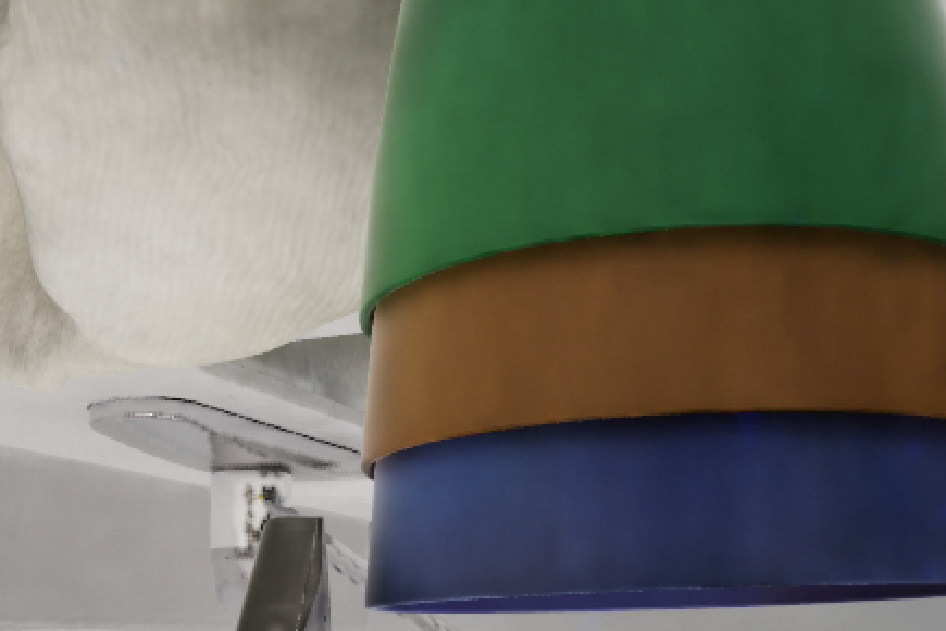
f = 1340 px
What is the forward (approach-axis) distance from the jaw tips to the spot at pixel (127, 22)? 6.1 centimetres
Is the gripper going to be short of the spot at pixel (107, 340) even after moving 6.5 centimetres in the direction it points? yes
what sideways move puts the gripper in line with the spot at pixel (127, 22)? left by 7.7 centimetres
How far does the spot at pixel (107, 340) sit to either side of the jaws? left by 9.3 centimetres
